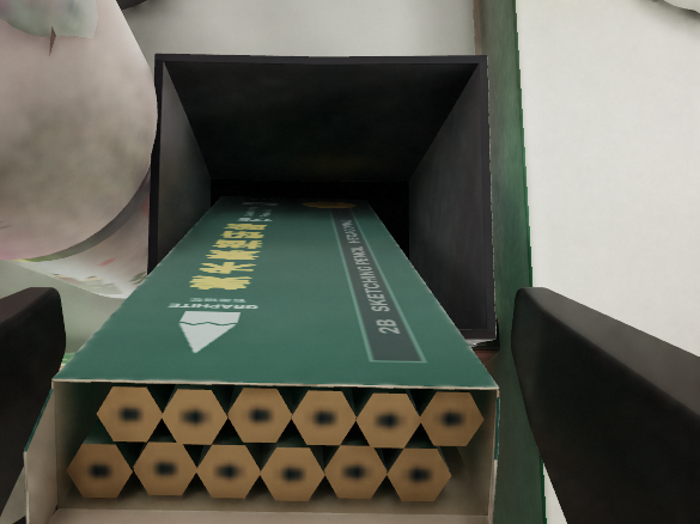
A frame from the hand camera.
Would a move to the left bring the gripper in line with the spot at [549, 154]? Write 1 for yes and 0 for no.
0

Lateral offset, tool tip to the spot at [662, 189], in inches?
right by 4 in

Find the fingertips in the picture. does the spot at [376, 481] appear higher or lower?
lower

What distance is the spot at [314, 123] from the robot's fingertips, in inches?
4 in

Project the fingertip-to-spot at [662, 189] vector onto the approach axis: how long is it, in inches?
4 in

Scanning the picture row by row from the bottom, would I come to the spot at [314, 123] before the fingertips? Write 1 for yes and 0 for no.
0

